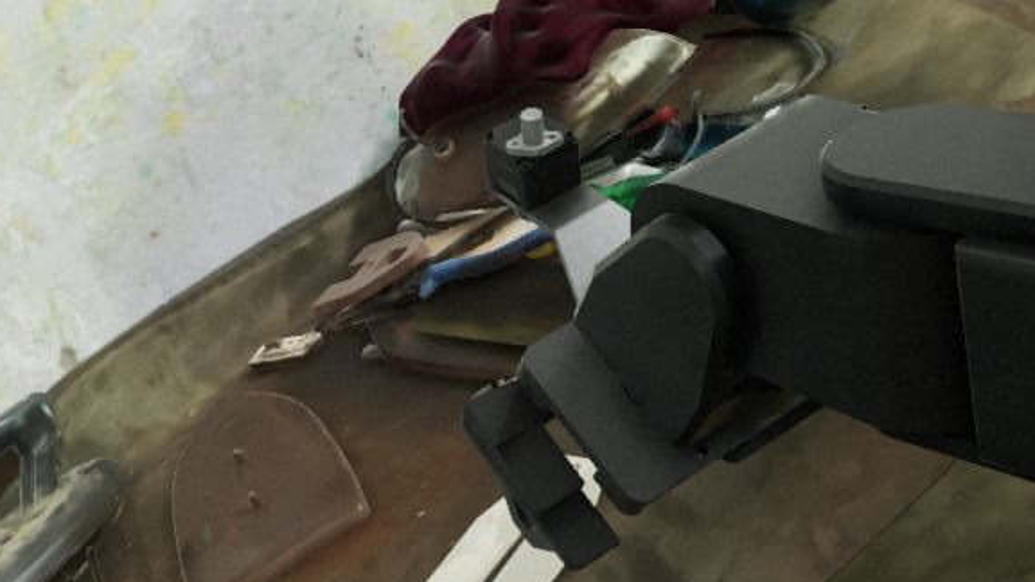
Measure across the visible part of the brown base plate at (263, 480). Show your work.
Real span ≈ 12.1 cm
Edge pixels: (174, 534), (329, 434)
Apparent span = √((329 − 174)² + (534 − 434)²) = 184 px
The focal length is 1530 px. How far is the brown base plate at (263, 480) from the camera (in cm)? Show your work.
Distance = focal length × real span ÷ apparent span = 1530 × 12.1 ÷ 184 = 100.6 cm
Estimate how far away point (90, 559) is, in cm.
103.6
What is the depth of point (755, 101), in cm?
107.1
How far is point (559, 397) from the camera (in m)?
0.501
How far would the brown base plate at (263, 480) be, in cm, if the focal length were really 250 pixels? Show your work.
Distance = focal length × real span ÷ apparent span = 250 × 12.1 ÷ 184 = 16.4 cm
